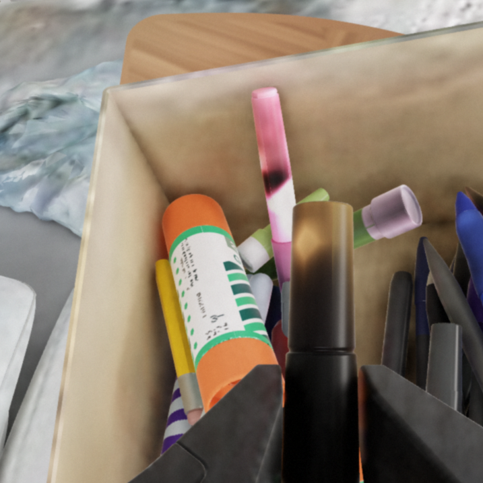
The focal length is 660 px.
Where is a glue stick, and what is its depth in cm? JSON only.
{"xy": [201, 234], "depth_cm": 24.2}
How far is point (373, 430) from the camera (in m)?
0.10
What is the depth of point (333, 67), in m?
0.22
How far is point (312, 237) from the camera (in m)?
0.10
